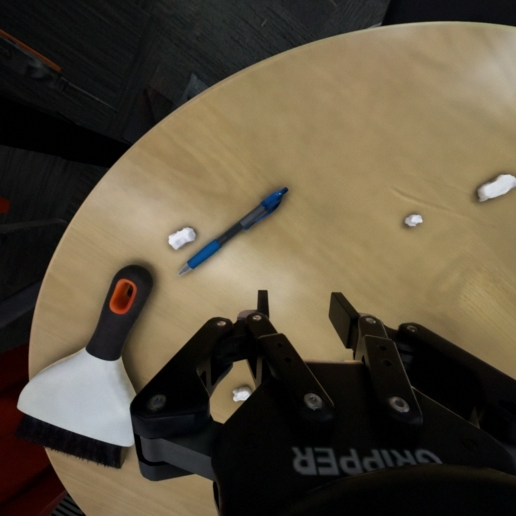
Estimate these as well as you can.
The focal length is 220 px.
With the gripper as reference, the white dustpan brush at (99,396) sits to the left.
To center on the blue pen at (254,215), the arm must translate left.
Comparing pixel (505,34) with pixel (53,446), the fingertips are nearer to pixel (505,34).
Seen from the wrist camera, pixel (257,148) is offset from the fingertips by thirty-one millimetres left.
